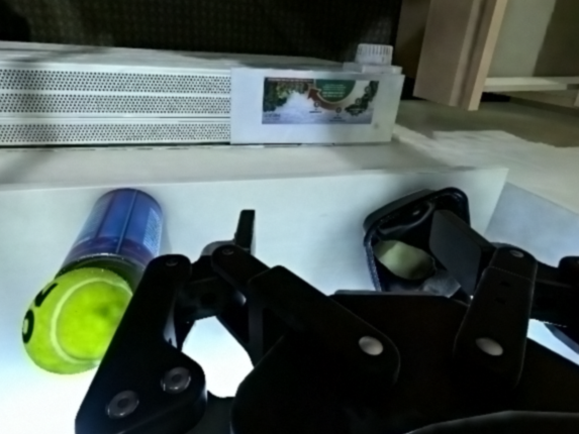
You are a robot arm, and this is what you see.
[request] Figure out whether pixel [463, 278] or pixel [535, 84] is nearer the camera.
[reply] pixel [463, 278]
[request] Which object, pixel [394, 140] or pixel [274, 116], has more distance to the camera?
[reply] pixel [394, 140]
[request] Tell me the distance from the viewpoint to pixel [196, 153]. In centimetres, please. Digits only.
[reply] 47.0
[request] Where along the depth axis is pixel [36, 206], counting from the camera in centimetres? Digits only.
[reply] 30.6
